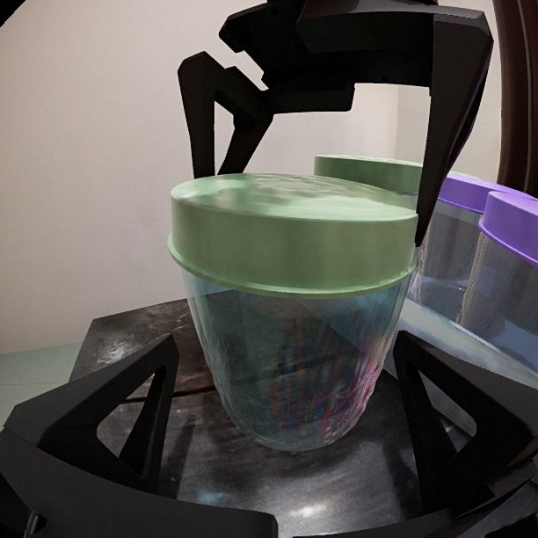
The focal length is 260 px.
In the end effector's frame, what displacement reaches the spot at (486, 218)?

Move the gripper 0.099 metres right, 0.055 metres up and 0.019 metres forward.

In the end effector's frame, what displacement reaches the spot at (213, 76)?

0.033 metres left, 0.117 metres up and 0.046 metres forward from the fingertips.

Looking at the image, is the spot at (420, 330) situated on the gripper's left or right?

Should be right.

